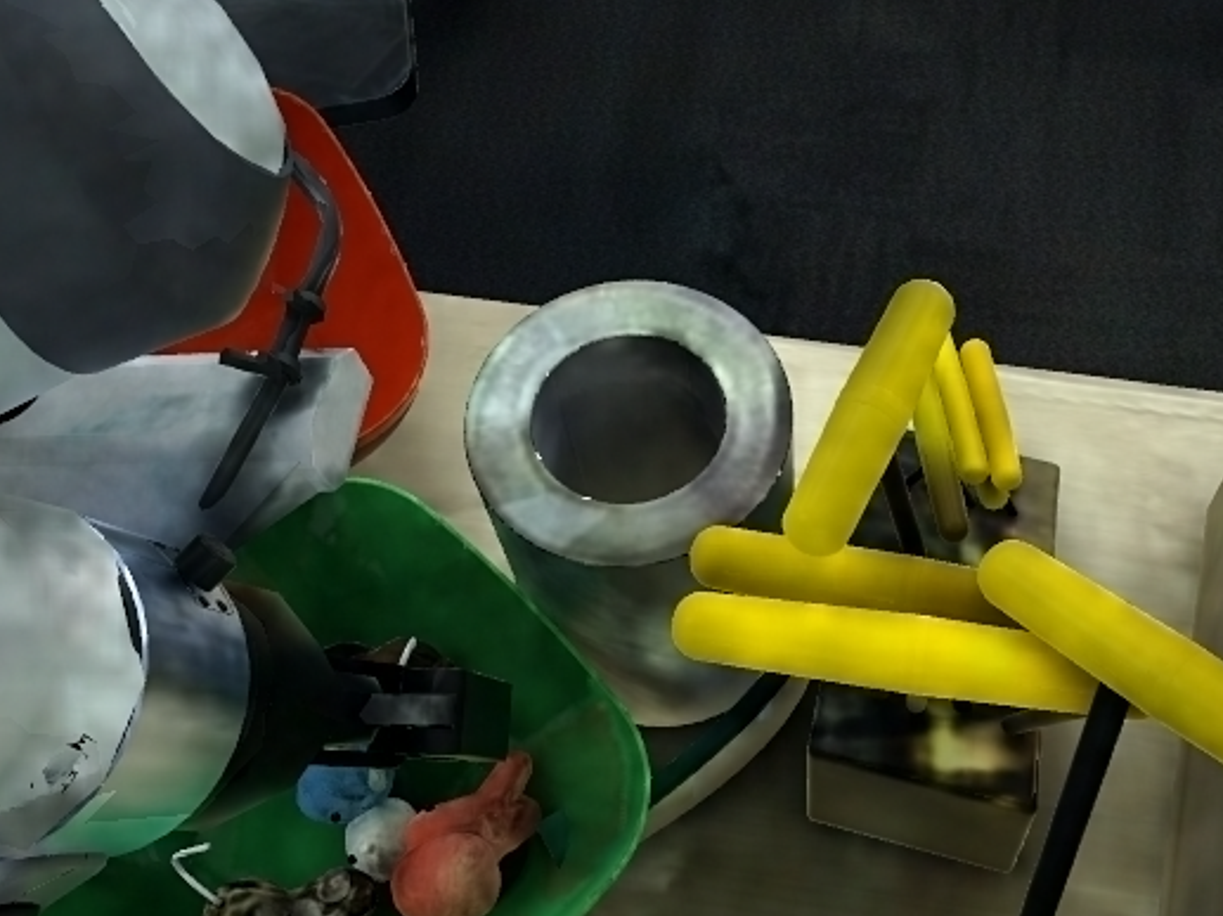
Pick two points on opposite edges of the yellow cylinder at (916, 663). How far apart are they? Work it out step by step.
Real size ≈ 10.9 cm
Endpoints: (671, 626), (1095, 690)
Size in pixels = √((1095 − 671)² + (690 − 626)²) = 429 px
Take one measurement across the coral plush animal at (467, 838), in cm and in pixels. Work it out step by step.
Real size ≈ 3.4 cm
Endpoints: (420, 812), (501, 857)
Size in pixels = √((501 − 420)² + (857 − 812)²) = 93 px
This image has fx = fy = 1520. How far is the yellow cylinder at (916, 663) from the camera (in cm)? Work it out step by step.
Distance from the camera = focal length × real size / size in pixels = 1520 × 10.9 / 429 = 38.6 cm
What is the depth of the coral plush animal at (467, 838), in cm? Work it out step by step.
Distance from the camera = focal length × real size / size in pixels = 1520 × 3.4 / 93 = 55.6 cm
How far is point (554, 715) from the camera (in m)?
0.55
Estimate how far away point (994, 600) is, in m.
0.39
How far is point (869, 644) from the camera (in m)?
0.39
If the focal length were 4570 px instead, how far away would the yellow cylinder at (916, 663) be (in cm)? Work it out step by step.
Distance from the camera = focal length × real size / size in pixels = 4570 × 10.9 / 429 = 116.1 cm
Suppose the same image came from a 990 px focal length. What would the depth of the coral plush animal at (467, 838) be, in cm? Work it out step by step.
Distance from the camera = focal length × real size / size in pixels = 990 × 3.4 / 93 = 36.2 cm
